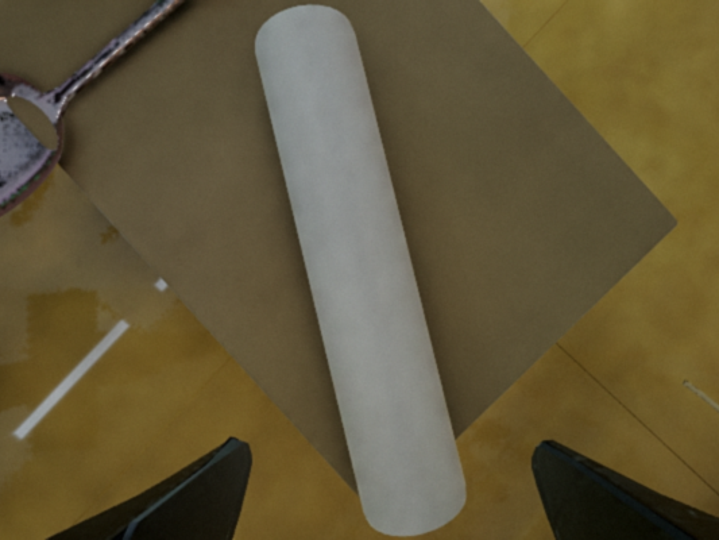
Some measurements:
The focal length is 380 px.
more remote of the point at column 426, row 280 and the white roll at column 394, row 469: the point at column 426, row 280
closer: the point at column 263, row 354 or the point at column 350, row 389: the point at column 350, row 389
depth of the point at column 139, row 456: 39 centimetres
